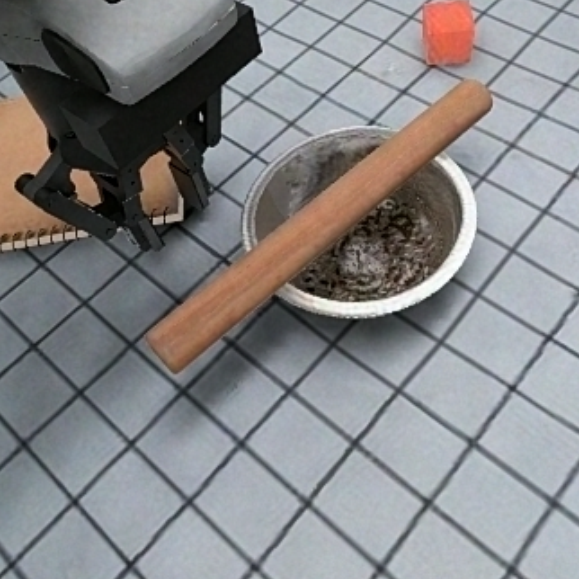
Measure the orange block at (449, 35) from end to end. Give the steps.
Physical size ≈ 4.8 cm
Opposite edges: (447, 2), (451, 62)
Size in pixels = √((451 − 447)² + (62 − 2)²) = 60 px
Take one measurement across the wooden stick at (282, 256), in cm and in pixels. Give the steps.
Physical size ≈ 24.4 cm
Opposite edges: (157, 357), (489, 91)
Size in pixels = √((489 − 157)² + (357 − 91)²) = 425 px
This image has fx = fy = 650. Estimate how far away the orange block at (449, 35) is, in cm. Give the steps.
Distance from the camera = focal length × physical size ÷ size in pixels = 650 × 4.8 ÷ 60 = 52.0 cm
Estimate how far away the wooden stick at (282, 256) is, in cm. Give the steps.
Distance from the camera = focal length × physical size ÷ size in pixels = 650 × 24.4 ÷ 425 = 37.3 cm
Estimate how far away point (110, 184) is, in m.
0.375
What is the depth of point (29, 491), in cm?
35.2
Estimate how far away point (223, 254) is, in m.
0.433
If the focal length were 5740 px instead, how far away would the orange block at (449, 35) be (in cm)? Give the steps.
Distance from the camera = focal length × physical size ÷ size in pixels = 5740 × 4.8 ÷ 60 = 459.2 cm
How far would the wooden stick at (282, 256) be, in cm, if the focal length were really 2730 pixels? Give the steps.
Distance from the camera = focal length × physical size ÷ size in pixels = 2730 × 24.4 ÷ 425 = 156.7 cm
